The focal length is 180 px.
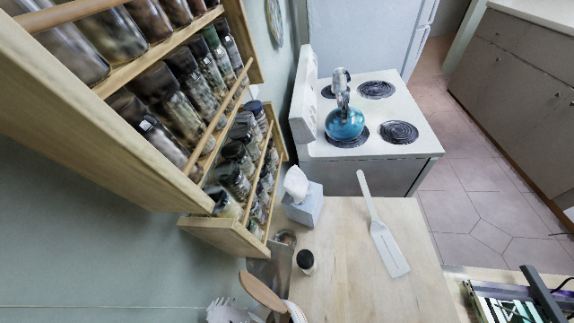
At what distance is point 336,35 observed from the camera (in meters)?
1.150

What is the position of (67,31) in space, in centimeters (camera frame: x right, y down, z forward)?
(-13.9, -8.2, 11.1)

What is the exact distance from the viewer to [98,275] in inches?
7.07

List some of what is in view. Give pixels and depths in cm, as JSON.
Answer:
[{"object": "wooden spoon", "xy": [265, 300], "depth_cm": 31.7}, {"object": "wooden spice shelf", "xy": [27, 113], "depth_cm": 10.6}, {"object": "blue kettle", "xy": [337, 126], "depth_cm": 81.3}, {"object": "pasta server", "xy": [219, 316], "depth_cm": 31.5}, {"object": "blue tissue box", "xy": [304, 192], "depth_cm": 55.9}]

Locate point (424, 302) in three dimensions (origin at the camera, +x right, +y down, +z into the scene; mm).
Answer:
(364, 373, 464)

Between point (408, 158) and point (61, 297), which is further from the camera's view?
point (408, 158)

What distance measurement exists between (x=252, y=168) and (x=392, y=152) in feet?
2.239

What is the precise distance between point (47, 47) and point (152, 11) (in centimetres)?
9.6

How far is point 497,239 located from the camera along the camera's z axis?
4.086 ft

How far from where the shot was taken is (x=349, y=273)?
21.11 inches

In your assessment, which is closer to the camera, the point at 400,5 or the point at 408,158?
the point at 408,158

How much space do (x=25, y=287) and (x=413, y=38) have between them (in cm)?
165.9

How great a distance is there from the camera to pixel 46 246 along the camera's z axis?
147mm

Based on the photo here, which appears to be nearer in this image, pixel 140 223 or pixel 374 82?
pixel 140 223

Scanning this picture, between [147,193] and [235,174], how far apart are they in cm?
12.9

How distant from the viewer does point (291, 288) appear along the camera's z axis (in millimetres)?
540

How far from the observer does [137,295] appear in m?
0.216

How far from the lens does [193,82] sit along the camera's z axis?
225 millimetres
